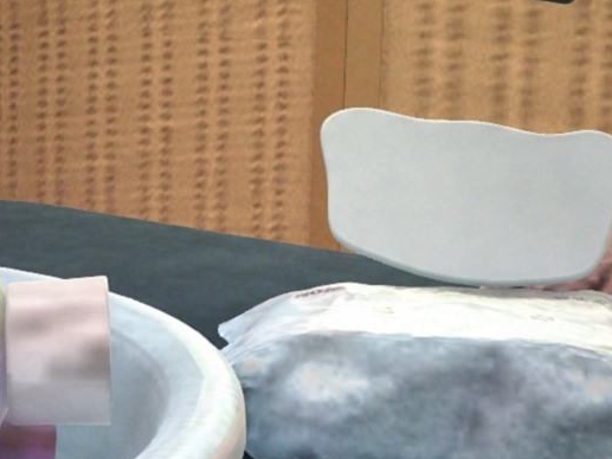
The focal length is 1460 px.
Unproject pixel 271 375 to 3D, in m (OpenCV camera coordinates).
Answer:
(-0.012, 0.050, 0.497)

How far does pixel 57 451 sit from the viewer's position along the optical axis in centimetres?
34.6

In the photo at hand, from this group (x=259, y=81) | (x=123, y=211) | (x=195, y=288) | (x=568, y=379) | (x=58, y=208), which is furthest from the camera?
(x=123, y=211)

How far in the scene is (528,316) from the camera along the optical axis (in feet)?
1.741

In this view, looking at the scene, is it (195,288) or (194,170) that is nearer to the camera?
(195,288)

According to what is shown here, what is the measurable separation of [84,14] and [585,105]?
493 millimetres

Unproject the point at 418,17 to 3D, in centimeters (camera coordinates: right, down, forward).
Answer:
(9.2, -17.3, 119.5)

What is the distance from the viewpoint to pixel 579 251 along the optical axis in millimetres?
562

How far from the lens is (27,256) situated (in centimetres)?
81.8

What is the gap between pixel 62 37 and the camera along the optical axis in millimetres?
1393

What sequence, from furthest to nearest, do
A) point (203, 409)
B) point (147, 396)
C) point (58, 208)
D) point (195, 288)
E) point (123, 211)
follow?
1. point (123, 211)
2. point (58, 208)
3. point (195, 288)
4. point (147, 396)
5. point (203, 409)

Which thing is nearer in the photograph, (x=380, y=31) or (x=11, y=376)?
(x=11, y=376)

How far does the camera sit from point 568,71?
1152 mm

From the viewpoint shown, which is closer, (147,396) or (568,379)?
(147,396)

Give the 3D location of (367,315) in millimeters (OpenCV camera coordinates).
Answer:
(22, 31, 523)

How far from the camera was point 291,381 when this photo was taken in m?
0.498

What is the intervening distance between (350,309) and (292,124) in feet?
2.444

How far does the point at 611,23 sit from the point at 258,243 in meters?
0.407

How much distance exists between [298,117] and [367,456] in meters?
0.786

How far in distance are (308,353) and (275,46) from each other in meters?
0.791

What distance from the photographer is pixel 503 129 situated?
0.584m

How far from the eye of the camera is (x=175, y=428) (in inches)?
10.20
